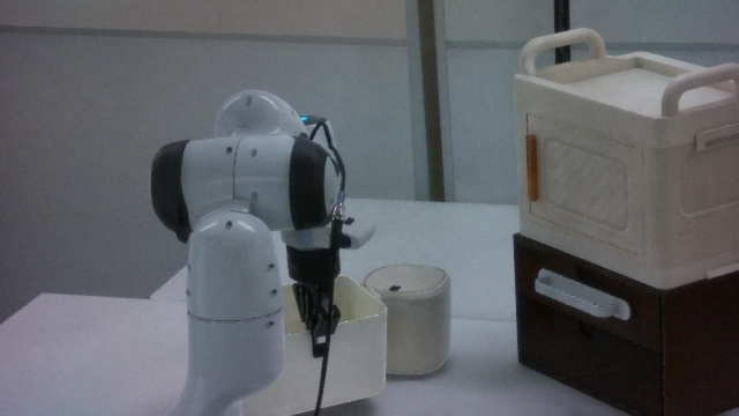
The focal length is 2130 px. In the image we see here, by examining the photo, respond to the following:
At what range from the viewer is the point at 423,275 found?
327.3 cm

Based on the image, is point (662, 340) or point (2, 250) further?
point (2, 250)

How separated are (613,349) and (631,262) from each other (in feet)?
0.490

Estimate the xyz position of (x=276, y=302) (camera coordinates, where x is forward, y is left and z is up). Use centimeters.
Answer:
(240.8, 10.5, -10.7)

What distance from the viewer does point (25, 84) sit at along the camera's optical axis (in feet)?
14.037

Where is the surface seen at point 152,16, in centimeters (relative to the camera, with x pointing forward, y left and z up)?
(415.6, 42.3, 37.3)

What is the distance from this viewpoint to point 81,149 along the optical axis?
14.071 feet

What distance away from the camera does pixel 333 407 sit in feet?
10.369

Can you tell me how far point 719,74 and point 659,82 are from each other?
0.252m

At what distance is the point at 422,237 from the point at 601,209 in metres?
0.902

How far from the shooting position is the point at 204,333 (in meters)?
2.396

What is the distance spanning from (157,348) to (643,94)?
90.4 cm

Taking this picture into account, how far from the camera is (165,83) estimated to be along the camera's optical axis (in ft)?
13.755

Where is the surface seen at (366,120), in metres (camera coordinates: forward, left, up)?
(4.099, 0.006, 0.168)

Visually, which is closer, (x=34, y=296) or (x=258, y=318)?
(x=258, y=318)

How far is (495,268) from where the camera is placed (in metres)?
3.709

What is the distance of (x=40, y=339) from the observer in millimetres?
3506

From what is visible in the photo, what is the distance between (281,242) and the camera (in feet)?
12.856

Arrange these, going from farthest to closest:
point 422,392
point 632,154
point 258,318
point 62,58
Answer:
point 62,58 → point 422,392 → point 632,154 → point 258,318

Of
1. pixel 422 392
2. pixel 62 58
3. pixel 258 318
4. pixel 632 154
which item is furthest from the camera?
pixel 62 58

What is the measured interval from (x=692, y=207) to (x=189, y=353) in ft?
2.760

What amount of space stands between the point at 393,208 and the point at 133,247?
1.936 ft

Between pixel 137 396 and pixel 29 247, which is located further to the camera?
pixel 29 247
